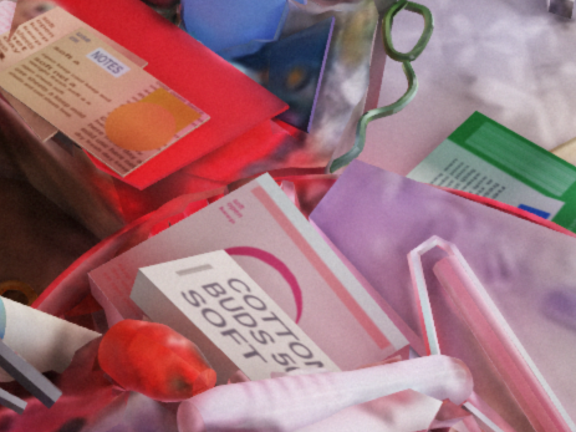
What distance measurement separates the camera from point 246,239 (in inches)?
20.89

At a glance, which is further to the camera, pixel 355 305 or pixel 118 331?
pixel 355 305

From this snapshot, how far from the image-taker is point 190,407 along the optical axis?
0.41 metres

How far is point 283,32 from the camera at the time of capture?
621 millimetres

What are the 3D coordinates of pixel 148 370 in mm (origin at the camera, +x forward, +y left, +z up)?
(451, 49, -54)

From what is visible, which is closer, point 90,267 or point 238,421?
point 238,421

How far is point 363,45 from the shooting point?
604 millimetres

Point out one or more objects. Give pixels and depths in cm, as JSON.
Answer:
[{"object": "tan card", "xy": [82, 77], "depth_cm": 59.0}]

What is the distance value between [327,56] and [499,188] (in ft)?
0.38

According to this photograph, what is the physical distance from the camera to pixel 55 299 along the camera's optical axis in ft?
1.75

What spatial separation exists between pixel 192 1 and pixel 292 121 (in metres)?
0.08

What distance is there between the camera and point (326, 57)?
1.979 feet

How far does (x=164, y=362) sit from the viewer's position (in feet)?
1.47

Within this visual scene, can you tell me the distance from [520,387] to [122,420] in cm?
14.8

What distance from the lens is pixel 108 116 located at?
22.58 inches

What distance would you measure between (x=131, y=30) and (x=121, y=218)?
3.55 inches

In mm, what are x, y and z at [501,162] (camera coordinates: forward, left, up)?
(665, -110, 28)

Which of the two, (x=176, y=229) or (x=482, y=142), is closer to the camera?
(x=176, y=229)
